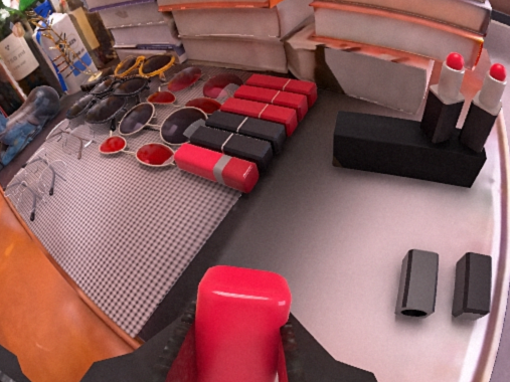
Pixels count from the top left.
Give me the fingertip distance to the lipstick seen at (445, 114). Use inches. I estimate 6.9 inches.
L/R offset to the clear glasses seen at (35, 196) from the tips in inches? 10.2 inches left to line up with the clear glasses seen at (35, 196).
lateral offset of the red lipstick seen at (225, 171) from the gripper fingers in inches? About 0.8 inches left, I think.
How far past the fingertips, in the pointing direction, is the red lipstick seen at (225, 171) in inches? Estimated 6.1 inches.
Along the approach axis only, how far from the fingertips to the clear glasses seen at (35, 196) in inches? That'd be 8.1 inches.
